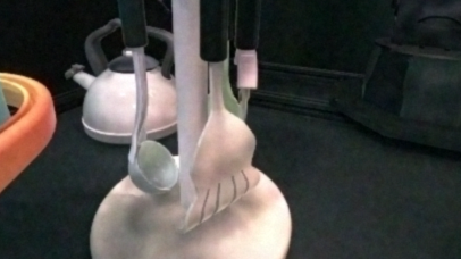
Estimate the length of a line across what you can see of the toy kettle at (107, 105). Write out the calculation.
Real span ≈ 12.3 cm
Edge pixels: (89, 35), (118, 143)
Apparent span = √((118 - 89)² + (143 - 35)²) = 112 px
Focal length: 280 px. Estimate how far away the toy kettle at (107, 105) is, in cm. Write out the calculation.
Depth = focal length · real span / apparent span = 280 · 12.3 / 112 = 30.8 cm
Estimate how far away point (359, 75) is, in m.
0.495
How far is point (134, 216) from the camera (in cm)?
18.6
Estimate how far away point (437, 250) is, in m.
0.179
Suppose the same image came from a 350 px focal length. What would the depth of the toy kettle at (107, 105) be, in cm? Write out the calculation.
Depth = focal length · real span / apparent span = 350 · 12.3 / 112 = 38.4 cm
